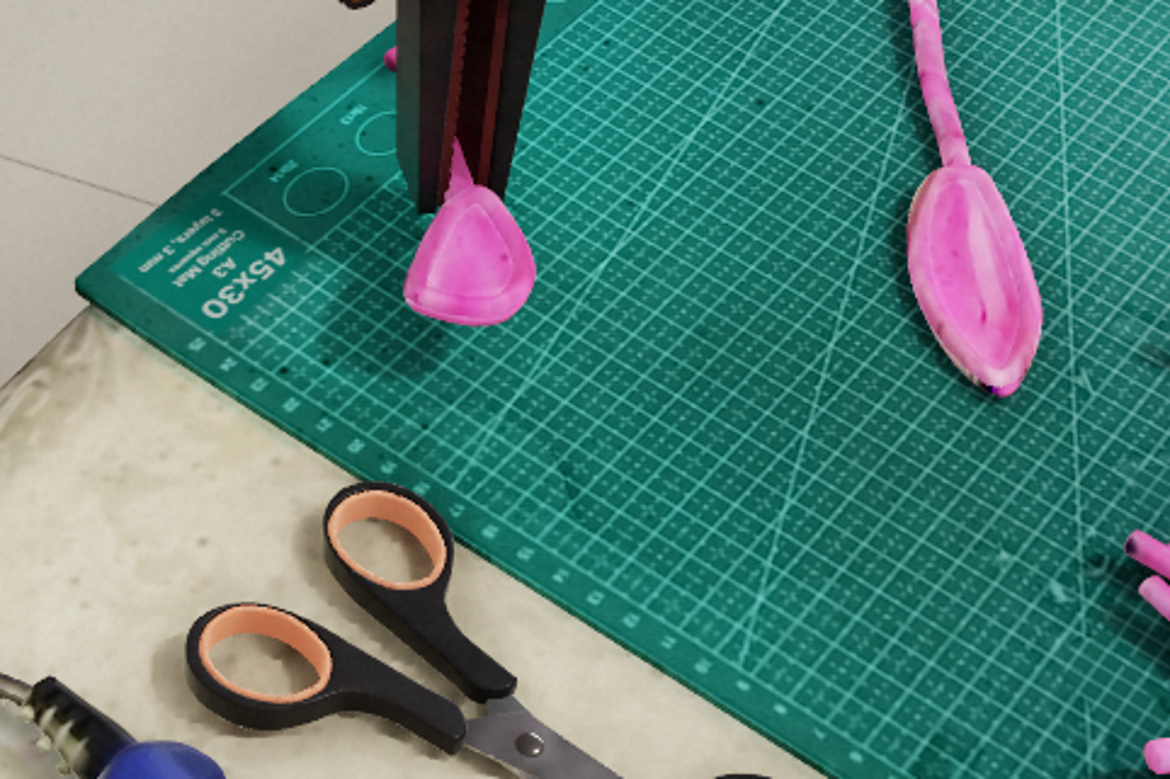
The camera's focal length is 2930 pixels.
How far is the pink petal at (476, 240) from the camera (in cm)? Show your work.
Real size ≈ 2.7 cm
Opposite edges: (430, 224), (533, 261)
Size in pixels = √((533 - 430)² + (261 - 224)²) = 109 px
Depth = focal length × real size / size in pixels = 2930 × 2.7 / 109 = 72.6 cm
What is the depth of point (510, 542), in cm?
68.6
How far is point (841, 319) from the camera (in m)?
0.75
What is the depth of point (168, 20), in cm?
192.7
